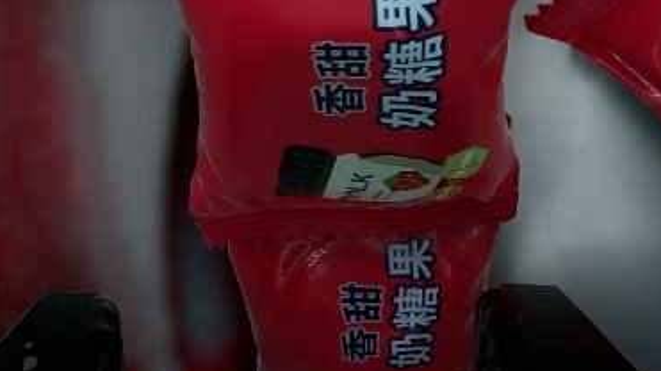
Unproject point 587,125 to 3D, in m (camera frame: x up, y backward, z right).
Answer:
(0.006, -0.108, 0.025)

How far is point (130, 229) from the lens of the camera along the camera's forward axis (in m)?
0.104

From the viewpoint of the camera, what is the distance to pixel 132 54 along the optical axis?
0.302ft

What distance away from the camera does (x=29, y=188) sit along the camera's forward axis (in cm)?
8.5

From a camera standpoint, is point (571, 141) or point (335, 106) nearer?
point (335, 106)

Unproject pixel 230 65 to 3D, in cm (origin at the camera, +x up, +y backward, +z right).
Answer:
(0.9, -7.9, -0.7)

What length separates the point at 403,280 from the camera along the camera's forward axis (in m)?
0.103

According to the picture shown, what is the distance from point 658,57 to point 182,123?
0.146 feet

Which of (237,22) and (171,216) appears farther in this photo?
(171,216)

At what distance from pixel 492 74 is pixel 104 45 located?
1.22 inches

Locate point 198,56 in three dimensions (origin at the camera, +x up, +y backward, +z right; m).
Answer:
(0.010, -0.081, -0.010)

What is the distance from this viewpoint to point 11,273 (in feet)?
0.286

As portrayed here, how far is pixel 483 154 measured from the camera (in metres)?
0.088

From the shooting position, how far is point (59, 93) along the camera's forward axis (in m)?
0.084

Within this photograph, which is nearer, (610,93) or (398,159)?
(398,159)

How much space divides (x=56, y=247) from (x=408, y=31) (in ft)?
0.122

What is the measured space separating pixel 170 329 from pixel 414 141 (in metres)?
0.044

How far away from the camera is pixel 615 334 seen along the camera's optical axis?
121mm

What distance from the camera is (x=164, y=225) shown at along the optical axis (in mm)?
109

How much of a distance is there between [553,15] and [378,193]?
26 millimetres
